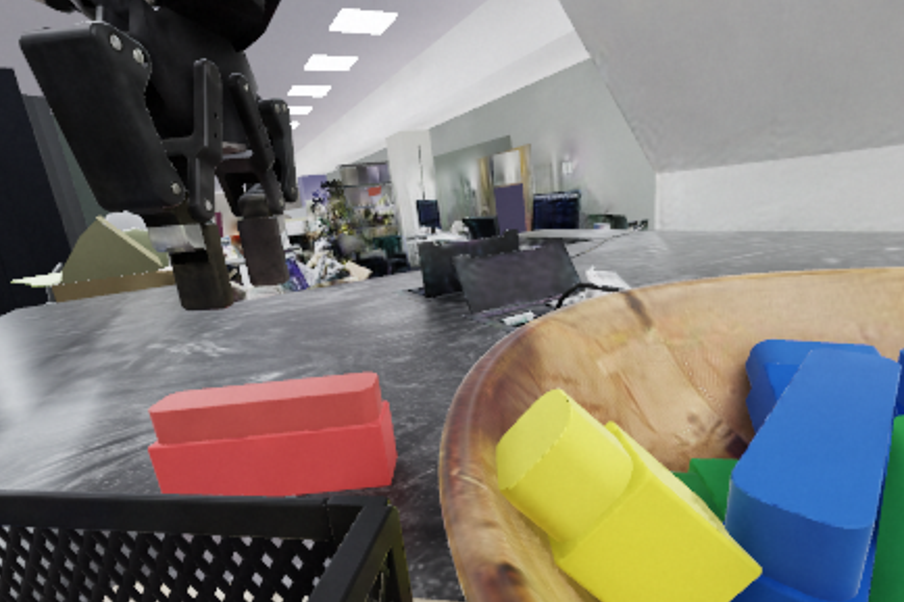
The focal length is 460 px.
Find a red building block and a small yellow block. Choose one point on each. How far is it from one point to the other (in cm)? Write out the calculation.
Red building block: at (348, 421), depth ≈ 25.0 cm
Small yellow block: at (648, 544), depth ≈ 10.7 cm
Offset in the image plane ≈ 10.6 cm
Depth offset = 25.0 − 10.7 = 14.3 cm
Straight-line distance = √(offset in the image plane² + depth offset²) = √(10.6² + 14.3²) = 17.8 cm
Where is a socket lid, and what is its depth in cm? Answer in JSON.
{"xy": [509, 278], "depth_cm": 66.7}
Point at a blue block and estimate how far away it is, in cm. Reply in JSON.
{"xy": [830, 532], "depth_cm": 9.9}
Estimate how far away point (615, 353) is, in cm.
24.2
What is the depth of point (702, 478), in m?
0.177
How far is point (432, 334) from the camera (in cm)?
55.3
